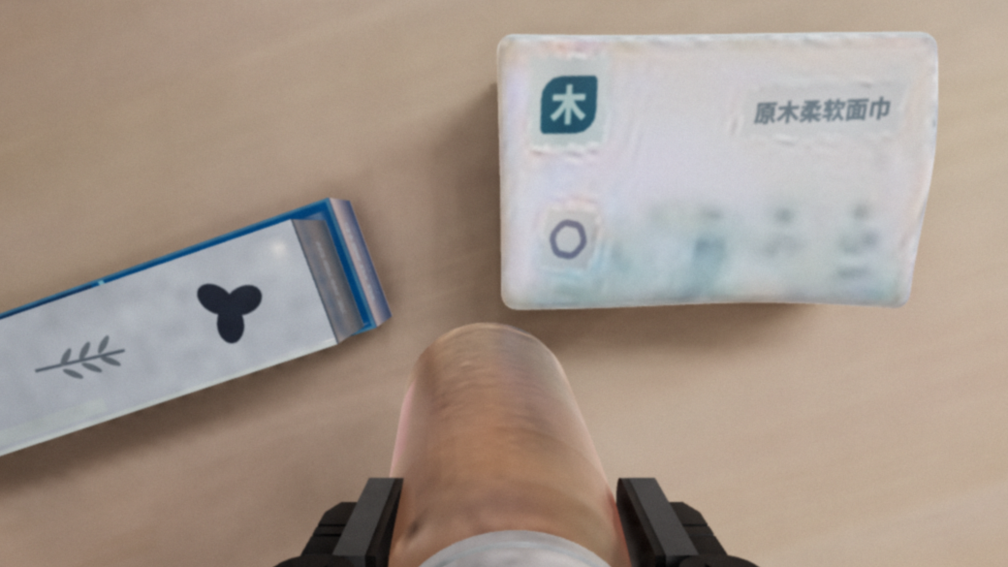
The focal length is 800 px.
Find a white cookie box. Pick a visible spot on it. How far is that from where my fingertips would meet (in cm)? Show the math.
Where the fingertips would meet: at (512, 534), depth: about 15.3 cm
White cookie box: at (63, 356), depth: about 27.0 cm
Forward = object depth - fingertip depth = 27.0 - 15.3 = 11.7 cm
Right of the fingertips: about -15.2 cm
Down from the fingertips: about -3.8 cm
Distance = sqrt(forward^2 + right^2 + down^2) = sqrt(11.7^2 + (-15.2)^2 + (-3.8)^2) = 19.6 cm
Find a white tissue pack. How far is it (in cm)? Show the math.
Location: (684, 141)
Edge pixels: (500, 171), (932, 169)
Apparent size = sqrt((932 - 500)^2 + (171 - 169)^2) = 432 px
Physical size: about 14.5 cm
Depth = focal length * physical size / apparent size = 800 * 14.5 / 432 = 26.9 cm
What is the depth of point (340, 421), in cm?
36.7
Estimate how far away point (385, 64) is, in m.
0.336
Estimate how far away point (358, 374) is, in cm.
36.2
